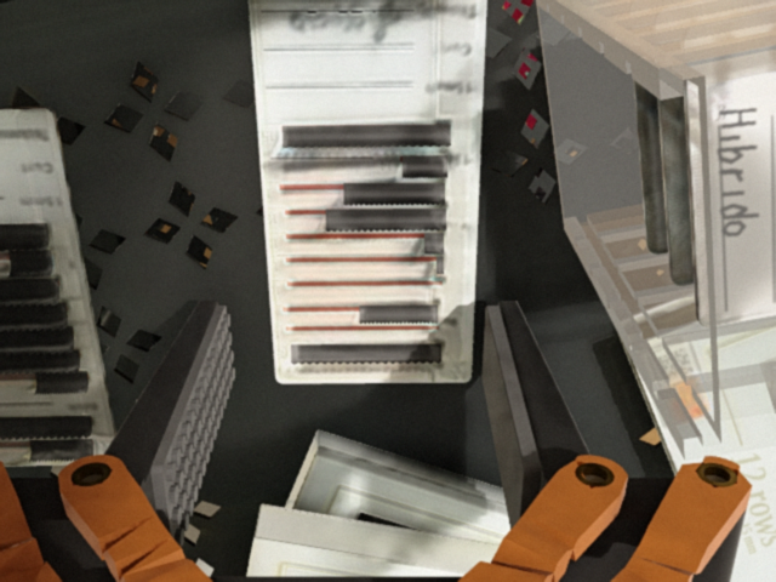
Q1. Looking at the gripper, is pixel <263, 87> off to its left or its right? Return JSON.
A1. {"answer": "left"}

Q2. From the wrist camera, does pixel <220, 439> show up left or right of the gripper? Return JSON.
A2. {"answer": "left"}

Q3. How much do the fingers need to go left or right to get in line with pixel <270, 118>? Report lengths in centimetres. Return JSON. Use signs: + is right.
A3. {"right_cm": -2.0}

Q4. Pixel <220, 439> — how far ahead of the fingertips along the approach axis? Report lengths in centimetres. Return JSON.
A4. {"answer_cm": 0.8}

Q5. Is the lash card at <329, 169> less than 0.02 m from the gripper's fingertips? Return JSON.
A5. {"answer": false}

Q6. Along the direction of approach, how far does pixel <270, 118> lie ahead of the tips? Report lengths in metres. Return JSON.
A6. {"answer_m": 0.007}

